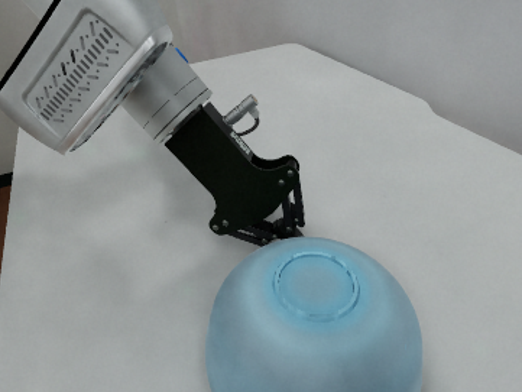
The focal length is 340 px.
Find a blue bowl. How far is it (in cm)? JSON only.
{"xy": [313, 355], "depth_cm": 17.1}
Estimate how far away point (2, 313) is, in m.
0.286
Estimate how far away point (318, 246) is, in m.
0.220
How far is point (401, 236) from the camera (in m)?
0.319
